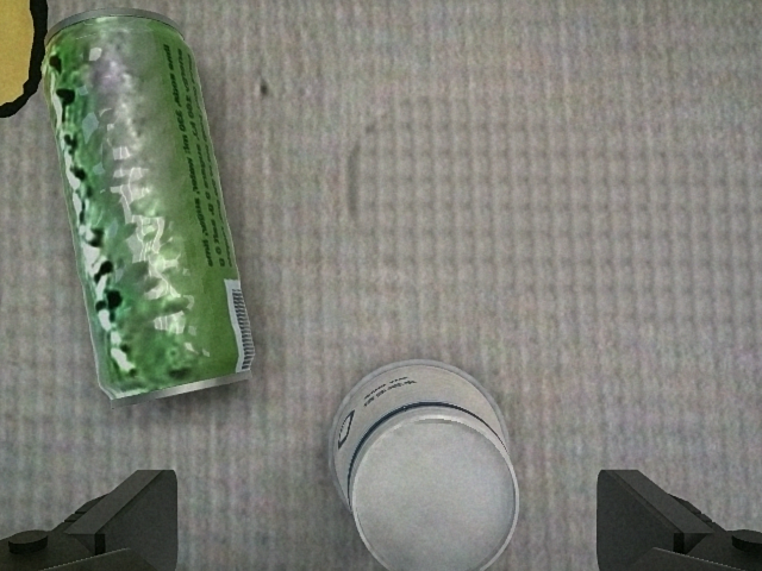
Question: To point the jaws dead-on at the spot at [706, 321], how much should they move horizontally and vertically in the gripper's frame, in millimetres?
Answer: Right 134 millimetres, then up 28 millimetres.

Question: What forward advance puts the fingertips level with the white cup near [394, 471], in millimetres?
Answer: About 66 millimetres.

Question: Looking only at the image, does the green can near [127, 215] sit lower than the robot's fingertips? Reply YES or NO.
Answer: NO.

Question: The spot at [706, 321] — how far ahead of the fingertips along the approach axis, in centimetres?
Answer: About 14.5 centimetres.

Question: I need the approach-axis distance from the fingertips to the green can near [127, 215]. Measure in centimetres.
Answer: About 9.6 centimetres.

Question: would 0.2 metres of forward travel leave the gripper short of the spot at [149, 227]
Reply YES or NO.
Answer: NO.

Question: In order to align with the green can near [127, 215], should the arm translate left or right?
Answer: Left.

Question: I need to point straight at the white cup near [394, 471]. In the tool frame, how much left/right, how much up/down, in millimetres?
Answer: Right 3 millimetres, then down 12 millimetres.

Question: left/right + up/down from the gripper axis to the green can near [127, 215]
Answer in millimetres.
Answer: Left 88 millimetres, then up 68 millimetres.

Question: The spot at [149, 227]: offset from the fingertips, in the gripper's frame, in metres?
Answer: Left 0.081 metres, then up 0.064 metres, then forward 0.096 metres.

